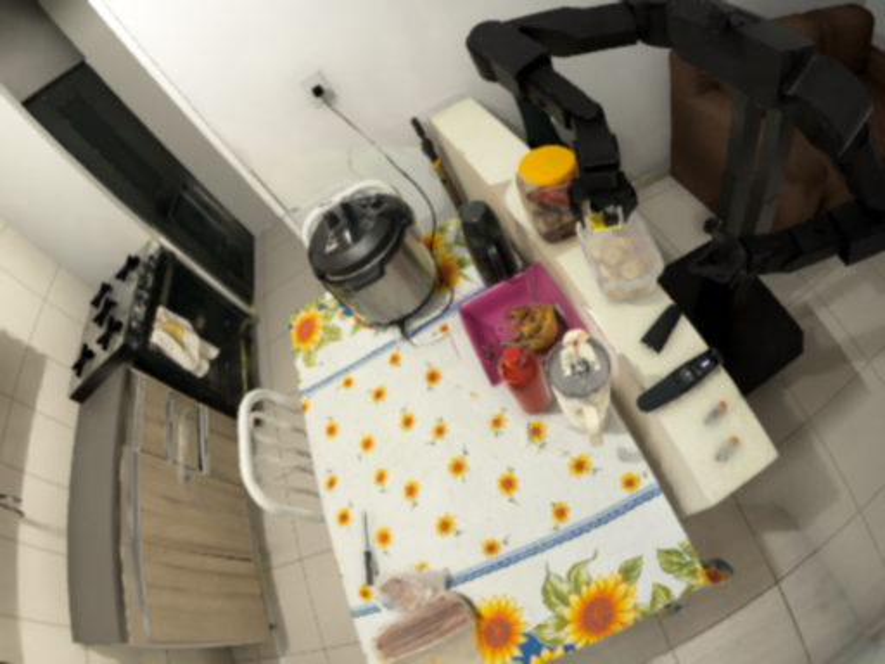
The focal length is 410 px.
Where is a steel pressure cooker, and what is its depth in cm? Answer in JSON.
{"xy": [394, 291], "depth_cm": 104.2}
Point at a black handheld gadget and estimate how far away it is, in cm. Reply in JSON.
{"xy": [693, 376], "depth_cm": 62.4}
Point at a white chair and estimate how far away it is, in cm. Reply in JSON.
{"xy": [270, 507], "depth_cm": 86.3}
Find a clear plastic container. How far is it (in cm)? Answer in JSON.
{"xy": [643, 263], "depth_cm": 69.4}
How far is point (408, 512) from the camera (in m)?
0.88
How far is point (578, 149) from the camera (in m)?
0.61
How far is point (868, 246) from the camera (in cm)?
48.7
